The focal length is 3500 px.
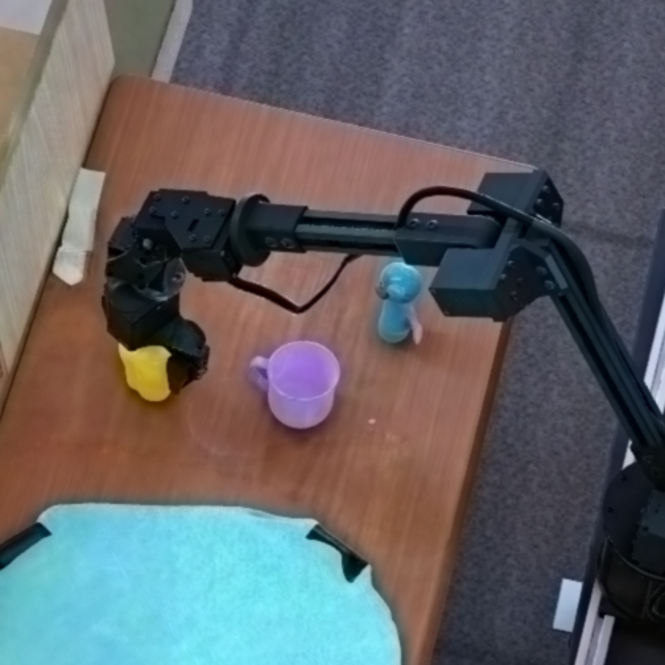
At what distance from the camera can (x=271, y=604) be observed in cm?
245.7

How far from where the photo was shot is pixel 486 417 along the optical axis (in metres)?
2.561

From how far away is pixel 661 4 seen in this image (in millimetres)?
3682

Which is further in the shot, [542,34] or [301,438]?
[542,34]

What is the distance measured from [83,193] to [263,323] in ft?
0.576

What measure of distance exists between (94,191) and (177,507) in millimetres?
282

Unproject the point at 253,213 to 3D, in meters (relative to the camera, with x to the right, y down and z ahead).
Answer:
(-0.053, -0.080, 2.343)

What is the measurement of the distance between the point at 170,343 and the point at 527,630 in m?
0.887

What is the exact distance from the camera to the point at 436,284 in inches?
87.98

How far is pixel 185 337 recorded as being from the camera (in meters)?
2.468

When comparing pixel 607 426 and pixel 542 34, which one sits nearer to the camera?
pixel 607 426

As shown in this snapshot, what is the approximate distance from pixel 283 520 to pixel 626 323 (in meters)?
1.025

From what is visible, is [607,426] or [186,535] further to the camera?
[607,426]

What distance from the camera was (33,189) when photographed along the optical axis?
8.318 feet

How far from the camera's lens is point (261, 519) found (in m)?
2.492

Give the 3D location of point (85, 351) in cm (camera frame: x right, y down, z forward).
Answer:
(-18.1, 1.4, 256.6)

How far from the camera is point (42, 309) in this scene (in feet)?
8.479
